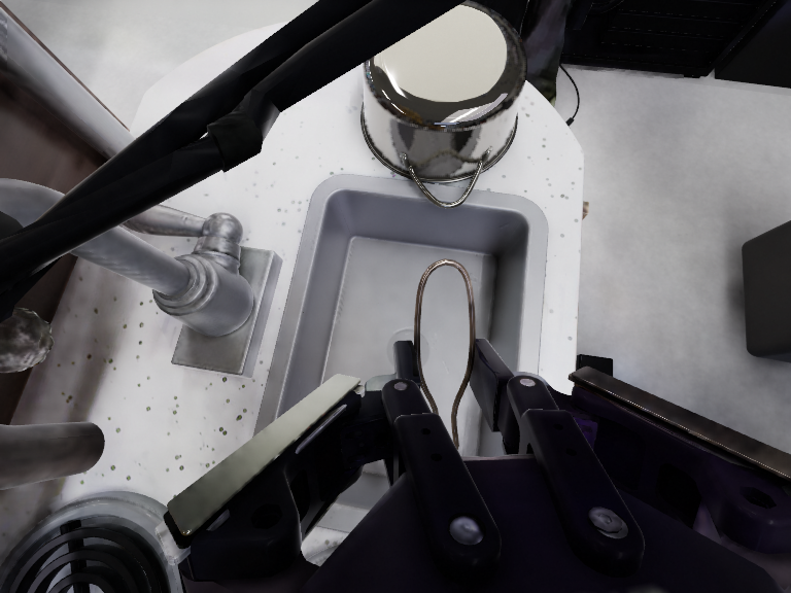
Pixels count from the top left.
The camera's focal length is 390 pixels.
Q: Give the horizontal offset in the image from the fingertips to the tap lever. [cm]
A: left 12.2 cm
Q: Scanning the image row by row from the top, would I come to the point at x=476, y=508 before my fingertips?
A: no
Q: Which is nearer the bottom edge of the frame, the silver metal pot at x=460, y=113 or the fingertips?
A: the fingertips
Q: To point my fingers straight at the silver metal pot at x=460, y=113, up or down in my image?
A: up
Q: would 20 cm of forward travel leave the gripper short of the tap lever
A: no
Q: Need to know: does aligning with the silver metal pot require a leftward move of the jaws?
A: no
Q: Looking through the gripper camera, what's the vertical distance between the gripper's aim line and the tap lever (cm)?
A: up 4.0 cm
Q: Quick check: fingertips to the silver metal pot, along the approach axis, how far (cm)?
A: roughly 12.6 cm
